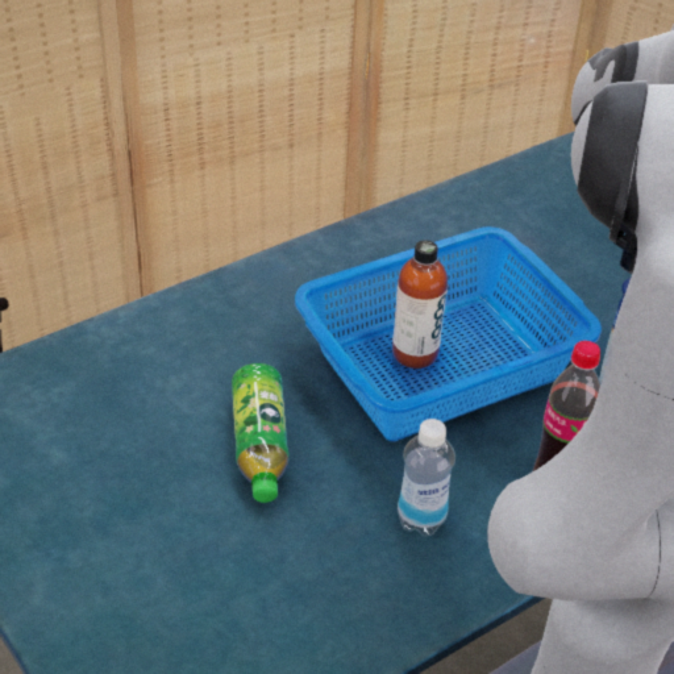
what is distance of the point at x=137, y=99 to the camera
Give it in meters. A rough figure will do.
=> The point at x=137, y=99 is at a depth of 2.3 m.
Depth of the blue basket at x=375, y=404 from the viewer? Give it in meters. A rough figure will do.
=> The range from the camera to the blue basket at x=375, y=404 is 1.5 m.
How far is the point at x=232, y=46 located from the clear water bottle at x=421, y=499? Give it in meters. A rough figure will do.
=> Measured point to point, the point at x=232, y=46 and the clear water bottle at x=421, y=499 are 1.2 m apart.
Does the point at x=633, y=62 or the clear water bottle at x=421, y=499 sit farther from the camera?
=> Of the point at x=633, y=62 and the clear water bottle at x=421, y=499, the more remote from the camera is the clear water bottle at x=421, y=499.
